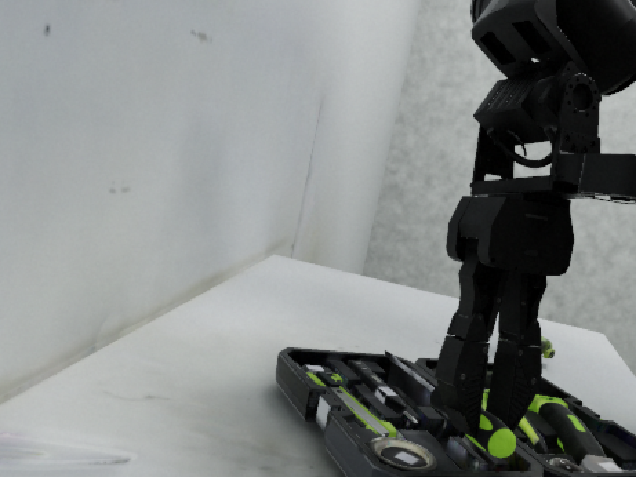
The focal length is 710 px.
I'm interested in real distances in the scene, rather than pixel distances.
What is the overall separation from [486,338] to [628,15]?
279 mm

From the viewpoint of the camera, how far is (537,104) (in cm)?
54.4

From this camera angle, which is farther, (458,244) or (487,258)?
(458,244)

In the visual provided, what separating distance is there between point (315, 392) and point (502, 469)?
0.168m

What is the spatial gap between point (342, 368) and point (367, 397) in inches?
2.49

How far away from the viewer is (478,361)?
549mm

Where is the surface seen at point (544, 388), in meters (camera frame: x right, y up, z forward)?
(0.248, -0.164, 0.788)

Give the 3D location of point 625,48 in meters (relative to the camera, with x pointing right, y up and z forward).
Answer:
(0.244, 0.151, 0.573)

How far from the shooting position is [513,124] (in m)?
0.575

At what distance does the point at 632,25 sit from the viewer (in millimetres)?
572

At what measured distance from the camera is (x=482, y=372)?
552 millimetres

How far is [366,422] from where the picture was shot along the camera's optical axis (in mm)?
605

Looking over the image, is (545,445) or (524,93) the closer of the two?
(524,93)

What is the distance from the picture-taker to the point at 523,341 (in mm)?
566

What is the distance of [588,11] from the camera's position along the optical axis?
0.558m

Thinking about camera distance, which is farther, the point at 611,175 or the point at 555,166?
the point at 555,166

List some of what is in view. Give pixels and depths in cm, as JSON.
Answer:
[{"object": "black voltage tester", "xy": [382, 389], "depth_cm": 66.9}]

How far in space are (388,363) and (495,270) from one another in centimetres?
23.8
